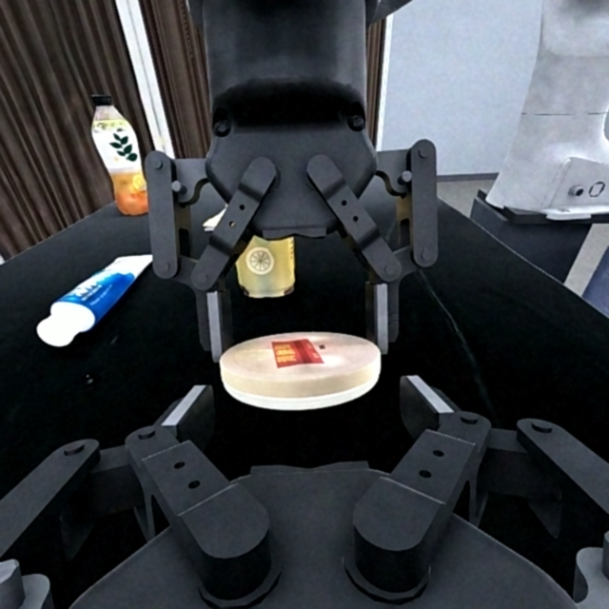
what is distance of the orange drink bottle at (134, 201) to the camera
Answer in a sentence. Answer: The image puts the orange drink bottle at (134, 201) at a depth of 0.61 m.
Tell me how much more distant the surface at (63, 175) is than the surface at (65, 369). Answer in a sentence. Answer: The camera's distance to the surface at (63, 175) is greater than its distance to the surface at (65, 369) by 0.60 m.
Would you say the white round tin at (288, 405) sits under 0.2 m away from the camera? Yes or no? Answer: Yes.
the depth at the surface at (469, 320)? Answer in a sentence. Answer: The image puts the surface at (469, 320) at a depth of 0.30 m.
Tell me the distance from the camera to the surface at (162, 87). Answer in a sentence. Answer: The surface at (162, 87) sits 0.90 m from the camera.
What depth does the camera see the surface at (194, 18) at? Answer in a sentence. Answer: The estimated depth of the surface at (194, 18) from the camera is 0.15 m.
